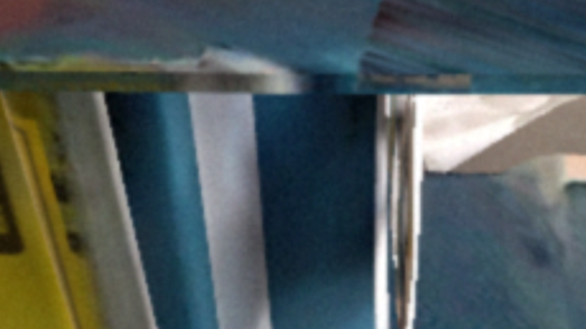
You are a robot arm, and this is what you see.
Q1. what depth is the point at (253, 225) at
Roughly is fine. Answer in a sentence.
A1. The z-distance from the camera to the point at (253, 225) is 17 centimeters.

Q2. What is the distance between the camera and the point at (414, 16)? Roughly is fine. Answer in a sentence.
A2. The z-distance from the camera to the point at (414, 16) is 10 centimeters.

Q3. distance the point at (29, 248) and the point at (131, 202)
Roughly is fine. Answer in a sentence.
A3. From the point at (29, 248) to the point at (131, 202) it is 2 centimeters.

